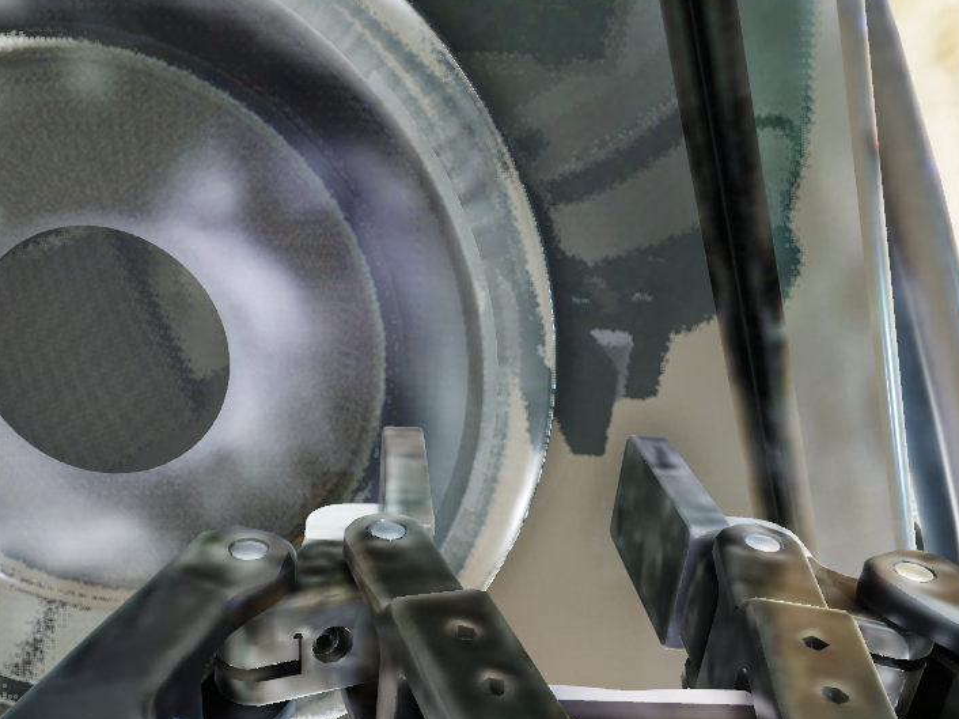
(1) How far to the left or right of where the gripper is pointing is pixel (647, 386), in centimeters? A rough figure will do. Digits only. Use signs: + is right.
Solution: 3
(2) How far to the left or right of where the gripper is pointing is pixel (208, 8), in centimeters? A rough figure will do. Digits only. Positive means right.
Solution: -5
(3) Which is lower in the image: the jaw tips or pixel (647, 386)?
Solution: The jaw tips.
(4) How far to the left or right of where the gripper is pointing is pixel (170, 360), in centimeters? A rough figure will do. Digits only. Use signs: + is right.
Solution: -7
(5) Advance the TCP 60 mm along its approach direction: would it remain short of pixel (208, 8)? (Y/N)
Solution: N.
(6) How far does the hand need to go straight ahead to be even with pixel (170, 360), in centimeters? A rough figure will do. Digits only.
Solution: 4
